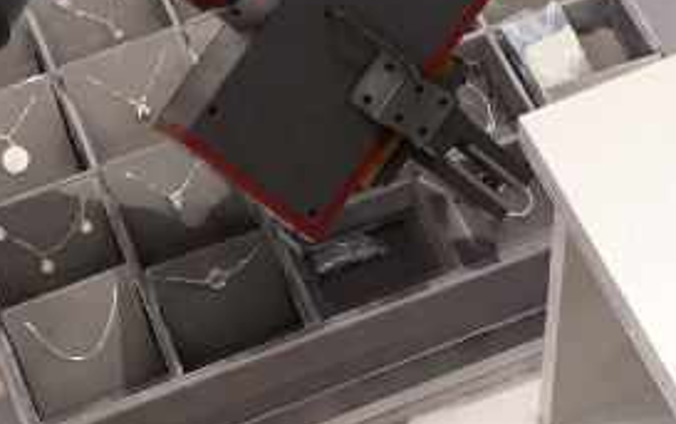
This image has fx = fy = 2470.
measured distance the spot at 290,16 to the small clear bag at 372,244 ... 0.17 m.
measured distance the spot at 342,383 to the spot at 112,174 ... 0.15 m.
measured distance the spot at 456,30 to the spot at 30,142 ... 0.24 m.
